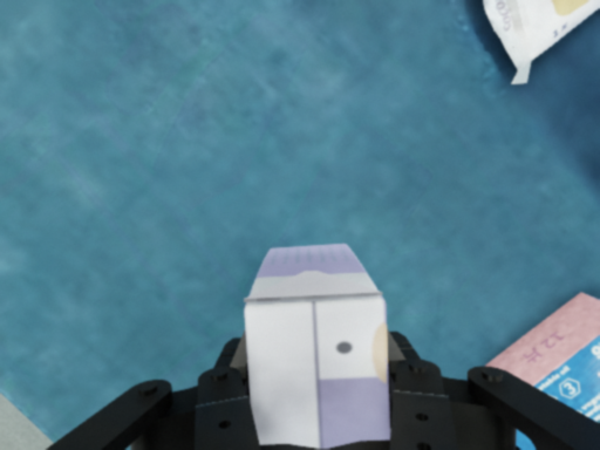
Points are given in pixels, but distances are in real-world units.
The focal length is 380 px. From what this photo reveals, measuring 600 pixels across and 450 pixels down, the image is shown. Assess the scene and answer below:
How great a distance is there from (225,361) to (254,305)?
33 mm

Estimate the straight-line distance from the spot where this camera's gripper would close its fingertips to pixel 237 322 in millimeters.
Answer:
154

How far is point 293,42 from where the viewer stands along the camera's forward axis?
0.267 m

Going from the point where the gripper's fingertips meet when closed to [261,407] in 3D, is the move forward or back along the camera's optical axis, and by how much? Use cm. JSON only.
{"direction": "back", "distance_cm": 3.7}

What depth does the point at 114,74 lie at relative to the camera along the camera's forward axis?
10.60 inches

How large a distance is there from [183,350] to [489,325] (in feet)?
0.774

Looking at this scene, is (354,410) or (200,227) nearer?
(354,410)

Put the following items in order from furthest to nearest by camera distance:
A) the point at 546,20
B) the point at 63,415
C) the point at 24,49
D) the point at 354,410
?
1. the point at 63,415
2. the point at 24,49
3. the point at 546,20
4. the point at 354,410

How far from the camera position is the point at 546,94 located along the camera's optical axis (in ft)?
0.888

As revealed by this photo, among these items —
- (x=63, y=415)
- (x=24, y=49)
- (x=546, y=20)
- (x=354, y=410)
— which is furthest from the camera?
(x=63, y=415)

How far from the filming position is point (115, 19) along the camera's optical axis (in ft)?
0.870

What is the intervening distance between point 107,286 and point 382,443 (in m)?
0.263

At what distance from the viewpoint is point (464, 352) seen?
292mm

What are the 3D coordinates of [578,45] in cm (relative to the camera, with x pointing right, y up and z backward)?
(19.6, 12.7, -26.7)

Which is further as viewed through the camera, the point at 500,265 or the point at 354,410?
the point at 500,265

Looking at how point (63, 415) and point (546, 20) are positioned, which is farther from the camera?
point (63, 415)

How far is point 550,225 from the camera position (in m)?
0.281

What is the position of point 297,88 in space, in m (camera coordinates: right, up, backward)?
(-0.002, 0.098, -0.270)

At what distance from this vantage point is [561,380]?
24.9 centimetres

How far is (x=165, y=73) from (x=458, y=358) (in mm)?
304

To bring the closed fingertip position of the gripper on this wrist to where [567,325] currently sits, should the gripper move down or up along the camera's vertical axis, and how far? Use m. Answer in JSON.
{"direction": "down", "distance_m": 0.022}

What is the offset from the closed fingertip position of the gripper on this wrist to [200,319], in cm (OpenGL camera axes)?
(-8.2, -2.3, -14.2)

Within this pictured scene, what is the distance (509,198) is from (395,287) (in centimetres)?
10.6

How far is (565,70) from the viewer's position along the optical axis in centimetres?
26.9

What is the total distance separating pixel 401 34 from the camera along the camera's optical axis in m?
0.266

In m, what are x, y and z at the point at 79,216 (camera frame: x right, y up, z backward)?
(-0.164, 0.007, -0.281)

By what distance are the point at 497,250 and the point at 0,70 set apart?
38.3cm
